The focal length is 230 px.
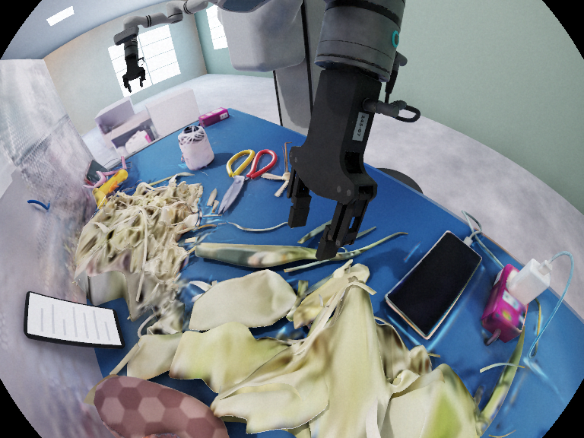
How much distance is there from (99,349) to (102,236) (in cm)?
19.4

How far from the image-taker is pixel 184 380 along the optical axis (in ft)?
0.69

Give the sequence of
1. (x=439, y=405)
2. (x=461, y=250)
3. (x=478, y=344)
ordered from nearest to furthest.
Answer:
(x=439, y=405), (x=478, y=344), (x=461, y=250)

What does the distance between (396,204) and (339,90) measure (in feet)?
0.94

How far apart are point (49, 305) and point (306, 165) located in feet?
1.23

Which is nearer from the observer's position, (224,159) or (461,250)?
(461,250)

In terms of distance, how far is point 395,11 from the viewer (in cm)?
9.5

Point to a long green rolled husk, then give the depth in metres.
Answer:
(265, 258), 0.298 metres

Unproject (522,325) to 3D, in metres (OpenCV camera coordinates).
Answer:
(0.290, 0.134, 0.161)

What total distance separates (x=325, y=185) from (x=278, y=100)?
81.8 centimetres

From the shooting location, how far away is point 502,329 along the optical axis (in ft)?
0.58

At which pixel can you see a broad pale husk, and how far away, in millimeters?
(258, 290), 277 millimeters

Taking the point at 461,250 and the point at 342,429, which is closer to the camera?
the point at 342,429

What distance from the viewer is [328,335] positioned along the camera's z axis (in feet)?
0.60

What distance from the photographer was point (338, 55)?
4.57 inches

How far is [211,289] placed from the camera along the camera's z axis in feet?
0.85

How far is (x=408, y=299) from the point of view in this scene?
0.25 m

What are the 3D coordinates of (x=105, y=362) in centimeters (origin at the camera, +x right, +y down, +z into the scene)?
(-27.8, 21.4, 21.2)

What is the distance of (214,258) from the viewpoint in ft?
1.03
